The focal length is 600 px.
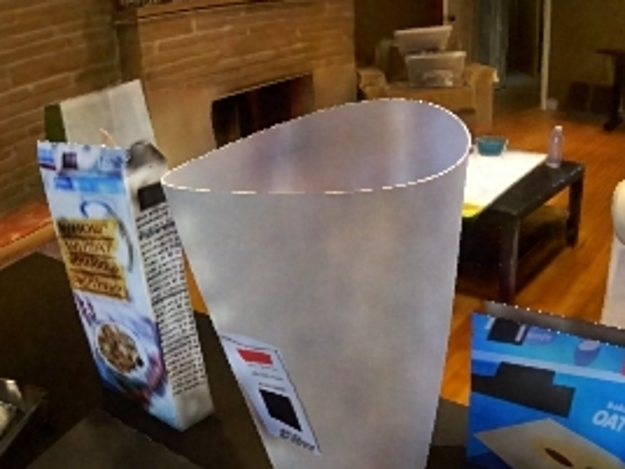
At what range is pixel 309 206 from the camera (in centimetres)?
32.1

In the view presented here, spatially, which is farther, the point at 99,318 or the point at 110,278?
the point at 99,318

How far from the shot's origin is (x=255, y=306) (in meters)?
0.361

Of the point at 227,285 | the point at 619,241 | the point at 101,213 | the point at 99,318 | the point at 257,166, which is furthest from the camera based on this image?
the point at 619,241

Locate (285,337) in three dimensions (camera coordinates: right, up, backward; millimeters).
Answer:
(-17, -63, -369)

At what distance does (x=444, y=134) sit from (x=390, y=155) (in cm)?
6.4

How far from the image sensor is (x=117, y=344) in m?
0.657

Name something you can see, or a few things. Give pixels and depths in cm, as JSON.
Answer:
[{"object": "tall white container", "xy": [309, 204], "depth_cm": 32.1}, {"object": "cereal box", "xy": [127, 260], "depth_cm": 56.6}, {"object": "blue snack box", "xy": [528, 390], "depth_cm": 47.0}]

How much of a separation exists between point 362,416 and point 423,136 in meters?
0.245

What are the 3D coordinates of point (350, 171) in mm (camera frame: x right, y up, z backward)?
(34, 58, -550)

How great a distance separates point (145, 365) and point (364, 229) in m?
0.385

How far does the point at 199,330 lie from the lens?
840mm

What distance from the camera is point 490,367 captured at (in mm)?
487

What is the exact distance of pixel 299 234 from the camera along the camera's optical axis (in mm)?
329

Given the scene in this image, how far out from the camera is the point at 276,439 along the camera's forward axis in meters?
0.443

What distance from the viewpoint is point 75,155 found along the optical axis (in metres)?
0.576

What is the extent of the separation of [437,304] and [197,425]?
359mm

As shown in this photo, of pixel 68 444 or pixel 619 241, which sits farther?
pixel 619 241
